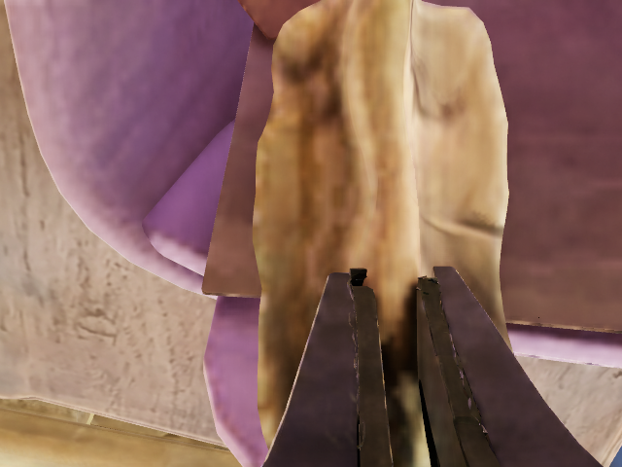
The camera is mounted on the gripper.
Prompt: Is it the case that the spot at pixel x=409, y=83 is closer to the camera than the spot at pixel x=283, y=16?
Response: yes

Prompt: In the actual world, the spot at pixel x=409, y=83 is how far from the spot at pixel x=26, y=339?
Response: 15.5 inches

Prompt: I'd like the distance from the camera to the spot at pixel x=131, y=156.
Response: 8.0 inches

